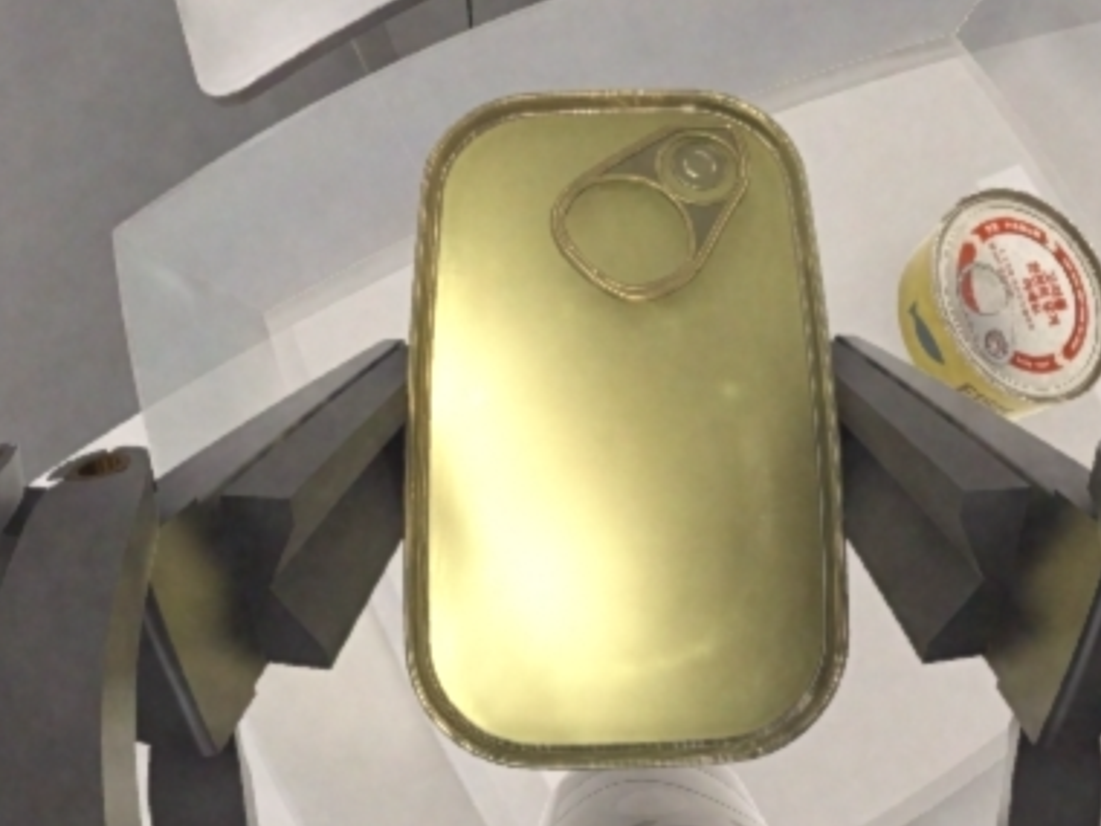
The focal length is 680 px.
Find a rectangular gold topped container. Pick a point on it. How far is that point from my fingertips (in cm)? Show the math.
Where the fingertips would meet: pixel (620, 384), depth ≈ 12.0 cm
Rectangular gold topped container: pixel (647, 311), depth ≈ 9.5 cm
Forward = object depth - fingertip depth = 9.5 - 12.0 = -2.5 cm
Right of the fingertips ≈ 0.3 cm
Down from the fingertips ≈ -0.9 cm
Total distance = sqrt(forward^2 + right^2 + down^2) = sqrt((-2.5)^2 + 0.3^2 + (-0.9)^2) = 2.7 cm
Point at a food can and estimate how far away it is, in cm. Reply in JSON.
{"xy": [972, 279], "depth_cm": 19.0}
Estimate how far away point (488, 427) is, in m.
0.092
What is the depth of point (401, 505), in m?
0.088
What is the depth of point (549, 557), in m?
0.088
